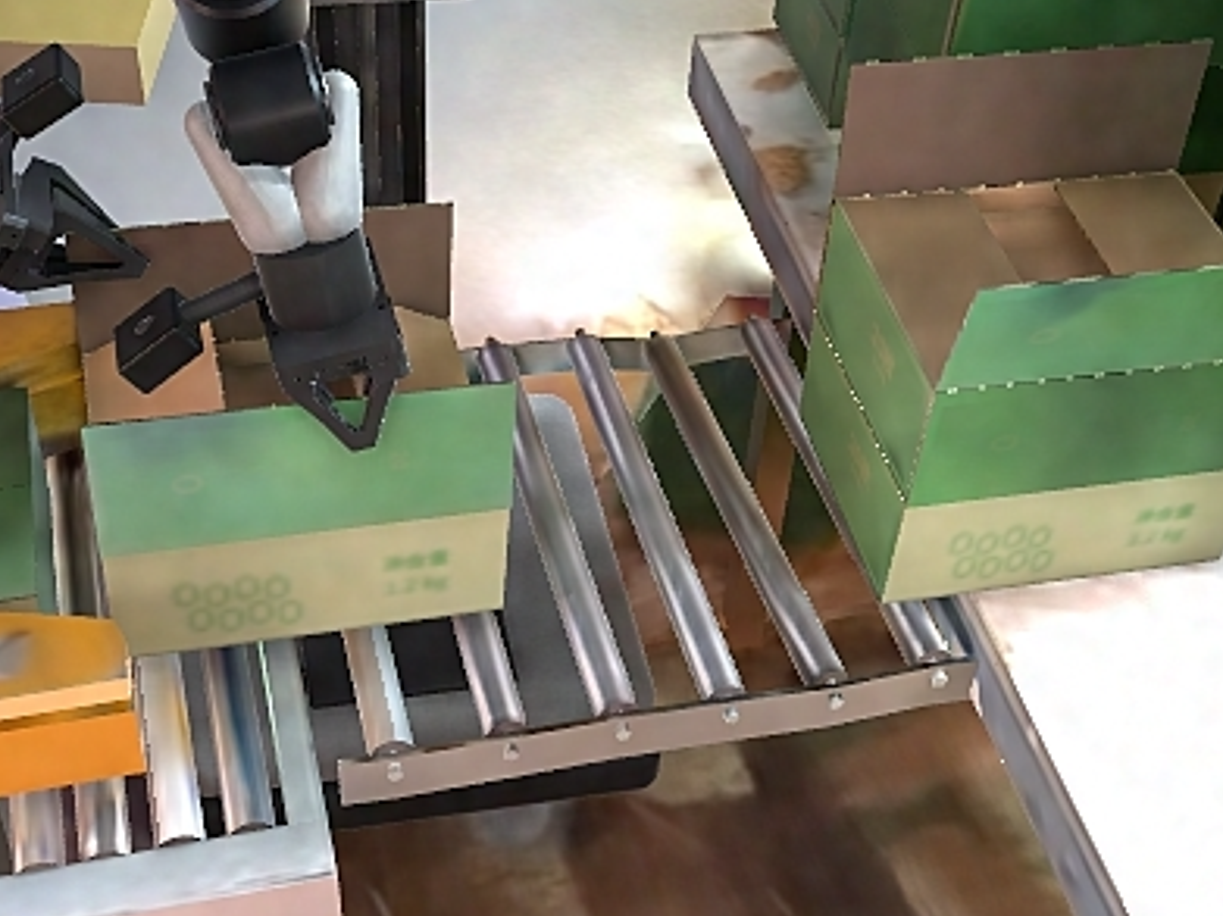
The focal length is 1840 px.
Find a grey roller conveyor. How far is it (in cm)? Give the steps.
Location: (598, 733)
Edge pixels: (341, 781), (975, 676)
Apparent size = √((975 - 341)² + (781 - 676)²) = 643 px
Actual size ≈ 40.3 cm
Distance from the camera = focal length · actual size / apparent size = 1840 · 40.3 / 643 = 115.3 cm
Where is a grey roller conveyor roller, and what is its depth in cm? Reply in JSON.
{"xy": [539, 489], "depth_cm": 125.2}
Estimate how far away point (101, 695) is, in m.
1.004
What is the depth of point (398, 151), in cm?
162.8
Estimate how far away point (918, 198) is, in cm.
116.0
